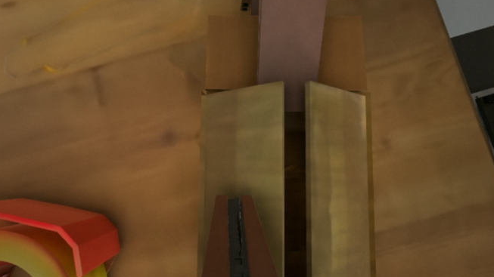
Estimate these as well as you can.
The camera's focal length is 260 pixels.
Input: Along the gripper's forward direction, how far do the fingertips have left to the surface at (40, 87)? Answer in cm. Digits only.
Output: 15.5
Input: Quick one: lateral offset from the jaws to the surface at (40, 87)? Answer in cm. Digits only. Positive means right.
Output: -16.6
